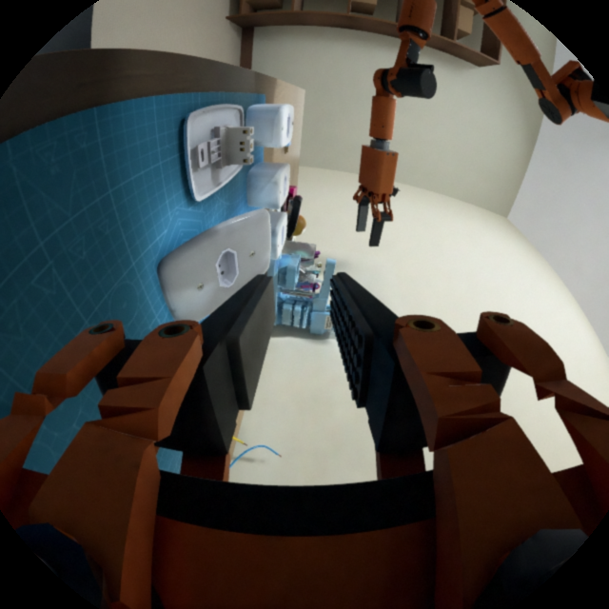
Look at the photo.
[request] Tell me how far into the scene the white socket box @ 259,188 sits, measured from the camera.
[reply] 31.8 cm
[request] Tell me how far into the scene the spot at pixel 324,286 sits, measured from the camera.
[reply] 60.8 cm
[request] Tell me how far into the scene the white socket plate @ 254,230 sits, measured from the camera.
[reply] 22.2 cm
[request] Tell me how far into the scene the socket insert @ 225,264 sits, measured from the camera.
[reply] 22.7 cm
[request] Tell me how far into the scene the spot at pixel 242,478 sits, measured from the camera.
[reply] 42.8 cm
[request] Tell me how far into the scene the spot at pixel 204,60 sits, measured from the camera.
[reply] 12.9 cm
